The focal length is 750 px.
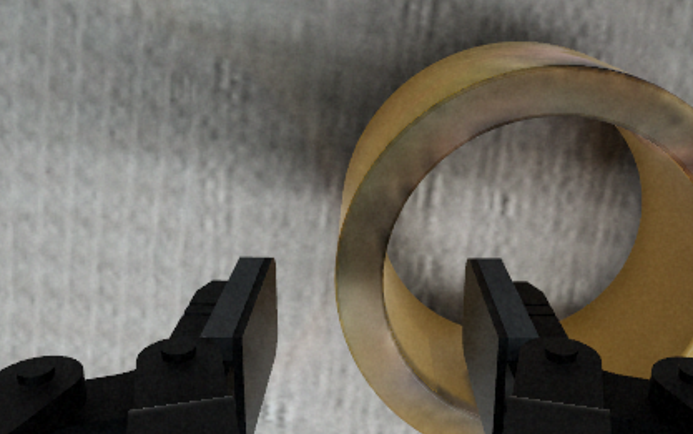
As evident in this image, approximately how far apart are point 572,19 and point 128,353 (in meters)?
0.158

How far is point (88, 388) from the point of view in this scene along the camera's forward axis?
0.115m

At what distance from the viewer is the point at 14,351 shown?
0.229 meters

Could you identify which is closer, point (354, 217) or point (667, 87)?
point (354, 217)

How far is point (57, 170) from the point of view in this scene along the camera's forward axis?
210 mm

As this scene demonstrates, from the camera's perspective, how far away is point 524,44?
0.190 m

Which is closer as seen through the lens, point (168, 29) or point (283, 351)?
point (168, 29)

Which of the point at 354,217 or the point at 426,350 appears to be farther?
the point at 426,350

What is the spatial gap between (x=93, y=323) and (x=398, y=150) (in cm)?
11.7

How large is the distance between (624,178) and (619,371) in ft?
0.179

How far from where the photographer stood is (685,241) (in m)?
0.181

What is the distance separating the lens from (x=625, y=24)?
194 mm

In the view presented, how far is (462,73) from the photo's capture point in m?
0.167

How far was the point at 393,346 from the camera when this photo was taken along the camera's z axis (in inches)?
6.79

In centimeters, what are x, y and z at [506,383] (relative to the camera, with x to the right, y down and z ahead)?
(2.6, 2.7, 12.1)

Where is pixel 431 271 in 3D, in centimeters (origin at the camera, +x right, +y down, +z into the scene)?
(2.5, 1.6, 21.8)

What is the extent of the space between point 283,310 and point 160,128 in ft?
0.205
